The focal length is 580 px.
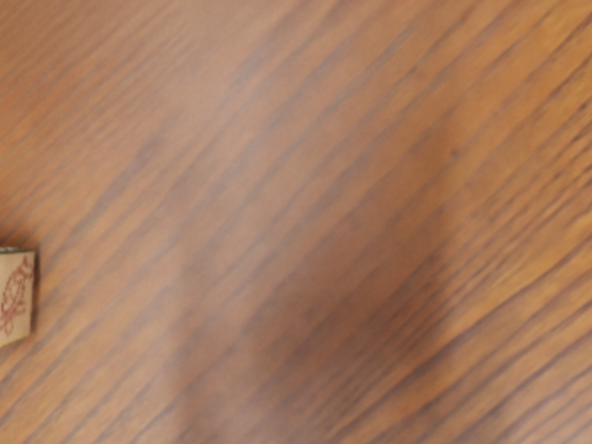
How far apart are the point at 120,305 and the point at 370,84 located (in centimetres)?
11.6

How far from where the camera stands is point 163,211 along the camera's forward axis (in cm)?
20.3

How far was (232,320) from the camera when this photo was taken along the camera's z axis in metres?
0.20

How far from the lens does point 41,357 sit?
202mm

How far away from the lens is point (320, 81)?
0.20m

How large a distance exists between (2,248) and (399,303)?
0.450 ft

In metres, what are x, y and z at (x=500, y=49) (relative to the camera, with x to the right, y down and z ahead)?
(0.069, -0.058, 0.204)

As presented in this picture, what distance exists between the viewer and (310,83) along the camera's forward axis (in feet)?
0.67

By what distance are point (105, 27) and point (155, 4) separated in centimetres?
1.9

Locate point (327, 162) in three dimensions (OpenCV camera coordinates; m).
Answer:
(0.011, -0.020, 0.203)

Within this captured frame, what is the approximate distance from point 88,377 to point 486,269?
14.5 cm

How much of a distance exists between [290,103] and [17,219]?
0.10 metres

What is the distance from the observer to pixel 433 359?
203 millimetres

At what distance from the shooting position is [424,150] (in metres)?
0.20

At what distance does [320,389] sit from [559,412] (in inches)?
3.29

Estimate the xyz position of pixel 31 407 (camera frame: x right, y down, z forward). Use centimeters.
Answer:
(-9.5, 6.6, 20.2)

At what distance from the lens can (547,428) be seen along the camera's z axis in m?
0.20

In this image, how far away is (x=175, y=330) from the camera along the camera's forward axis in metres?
0.20
